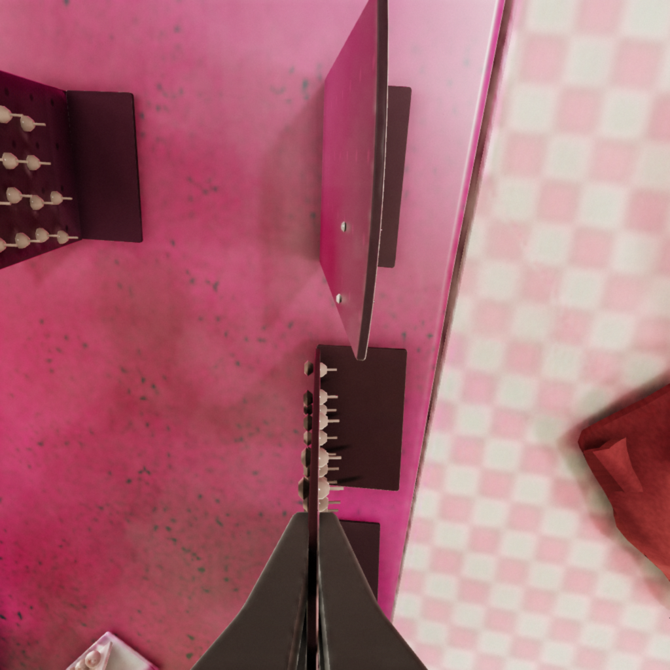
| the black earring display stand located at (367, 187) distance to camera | 85 millimeters. |
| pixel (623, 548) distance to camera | 217 millimeters. |
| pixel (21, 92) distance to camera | 151 millimeters. |
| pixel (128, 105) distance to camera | 180 millimeters. |
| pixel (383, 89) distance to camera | 77 millimeters. |
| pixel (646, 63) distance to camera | 160 millimeters. |
